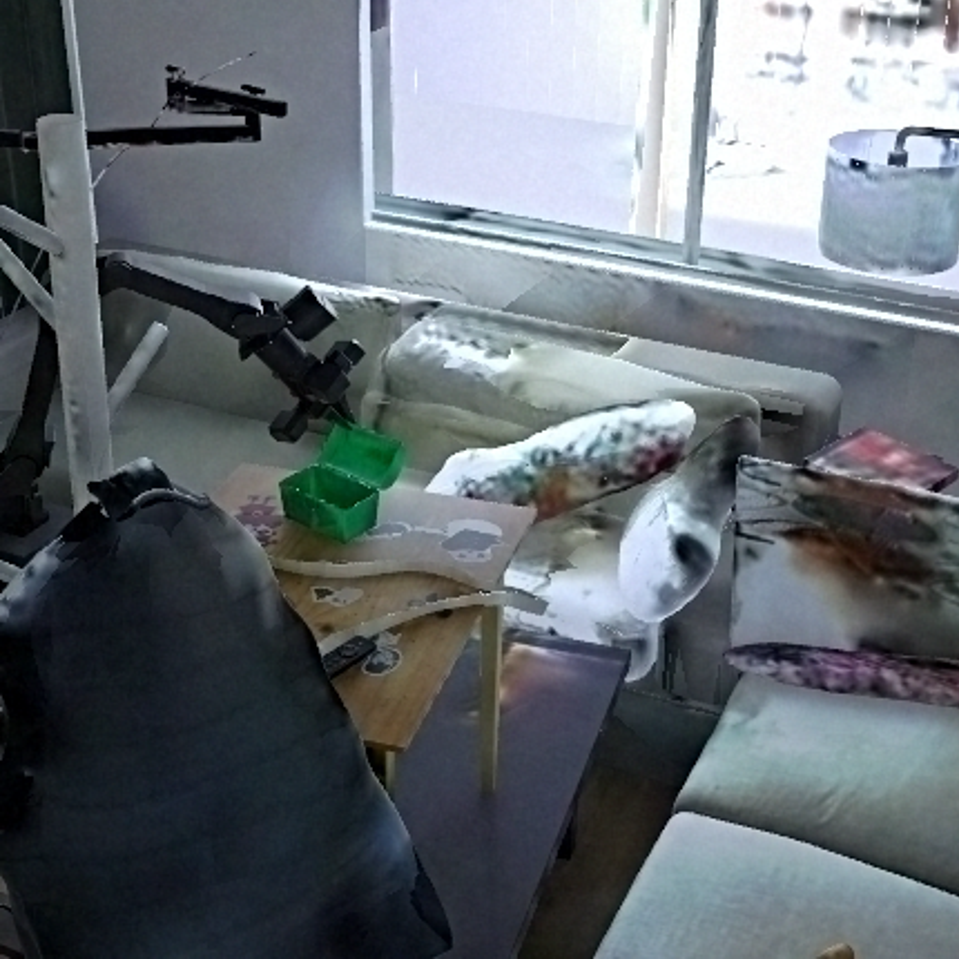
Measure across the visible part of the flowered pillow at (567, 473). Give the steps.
Actual span ≈ 19.5 cm
Endpoints: (552, 426), (579, 508)
Span in the image = √((579 - 552)² + (508 - 426)²) = 86 px
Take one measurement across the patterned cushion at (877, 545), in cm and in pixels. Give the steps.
Actual span ≈ 32.3 cm
Endpoints: (867, 653), (883, 484)
Span in the image = √((883 - 867)² + (653 - 484)²) = 170 px
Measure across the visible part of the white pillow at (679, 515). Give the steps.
Actual span ≈ 41.4 cm
Endpoints: (640, 619), (712, 430)
Span in the image = √((712 - 640)² + (619 - 430)²) = 202 px
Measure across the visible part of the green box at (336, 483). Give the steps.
Actual span ≈ 17.8 cm
Endpoints: (315, 530), (362, 428)
Span in the image = √((362 - 315)² + (530 - 428)²) = 112 px
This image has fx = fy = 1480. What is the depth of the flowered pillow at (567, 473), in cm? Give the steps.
Distance = focal length · actual span / span in the image = 1480 · 19.5 / 86 = 335.6 cm
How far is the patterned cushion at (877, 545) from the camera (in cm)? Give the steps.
Distance = focal length · actual span / span in the image = 1480 · 32.3 / 170 = 281.2 cm
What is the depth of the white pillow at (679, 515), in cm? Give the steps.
Distance = focal length · actual span / span in the image = 1480 · 41.4 / 202 = 303.3 cm
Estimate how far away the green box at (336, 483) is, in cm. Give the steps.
Distance = focal length · actual span / span in the image = 1480 · 17.8 / 112 = 235.2 cm
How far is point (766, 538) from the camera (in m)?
2.840
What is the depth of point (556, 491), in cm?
316.5
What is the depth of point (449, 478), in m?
3.242
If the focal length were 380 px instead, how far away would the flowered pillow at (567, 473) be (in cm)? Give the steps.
Distance = focal length · actual span / span in the image = 380 · 19.5 / 86 = 86.2 cm
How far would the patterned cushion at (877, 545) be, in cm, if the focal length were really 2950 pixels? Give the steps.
Distance = focal length · actual span / span in the image = 2950 · 32.3 / 170 = 560.5 cm
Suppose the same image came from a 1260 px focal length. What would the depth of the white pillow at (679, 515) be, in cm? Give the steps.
Distance = focal length · actual span / span in the image = 1260 · 41.4 / 202 = 258.2 cm
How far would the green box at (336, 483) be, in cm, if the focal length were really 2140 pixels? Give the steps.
Distance = focal length · actual span / span in the image = 2140 · 17.8 / 112 = 340.1 cm
